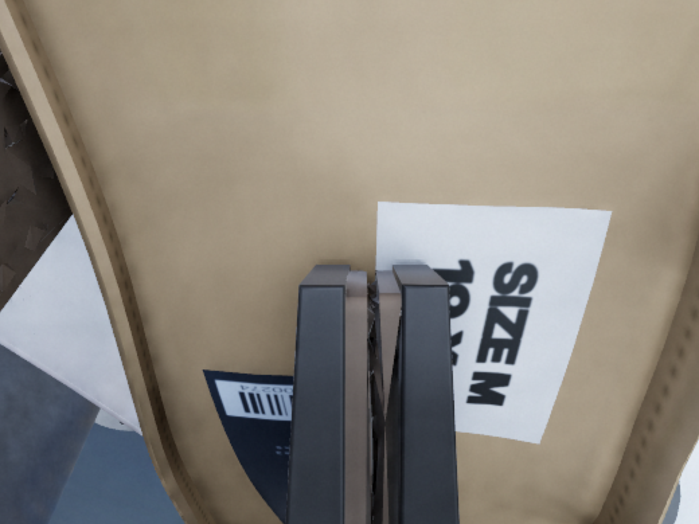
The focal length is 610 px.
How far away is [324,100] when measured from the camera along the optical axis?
0.060 metres

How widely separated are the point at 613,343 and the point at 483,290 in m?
0.019

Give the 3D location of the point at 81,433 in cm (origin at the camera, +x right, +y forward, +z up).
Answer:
(-20.2, 45.6, -12.9)

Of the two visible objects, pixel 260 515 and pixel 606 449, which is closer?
pixel 606 449

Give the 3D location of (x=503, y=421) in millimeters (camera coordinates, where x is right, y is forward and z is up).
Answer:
(22, 88, -23)

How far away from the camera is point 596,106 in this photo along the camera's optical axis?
63 millimetres

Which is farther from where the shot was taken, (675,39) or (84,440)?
(84,440)

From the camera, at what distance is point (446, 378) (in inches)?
2.14

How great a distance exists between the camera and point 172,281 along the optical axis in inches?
3.11

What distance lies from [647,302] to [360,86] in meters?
0.044

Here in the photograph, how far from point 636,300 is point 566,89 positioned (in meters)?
0.029

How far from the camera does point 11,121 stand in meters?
0.071

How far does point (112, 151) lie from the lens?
68 millimetres

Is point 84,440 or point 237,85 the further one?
point 84,440

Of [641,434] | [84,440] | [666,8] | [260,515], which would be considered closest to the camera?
[666,8]

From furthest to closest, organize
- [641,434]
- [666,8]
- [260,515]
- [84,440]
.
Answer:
[84,440] → [260,515] → [641,434] → [666,8]

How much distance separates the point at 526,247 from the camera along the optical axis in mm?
71

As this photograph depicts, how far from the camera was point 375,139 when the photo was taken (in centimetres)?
6.3

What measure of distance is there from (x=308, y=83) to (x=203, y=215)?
0.021m

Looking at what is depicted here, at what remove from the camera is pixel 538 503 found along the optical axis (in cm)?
10.3

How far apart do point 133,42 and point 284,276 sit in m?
0.031

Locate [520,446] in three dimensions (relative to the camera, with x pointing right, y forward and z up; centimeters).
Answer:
(2.6, 9.2, -2.8)
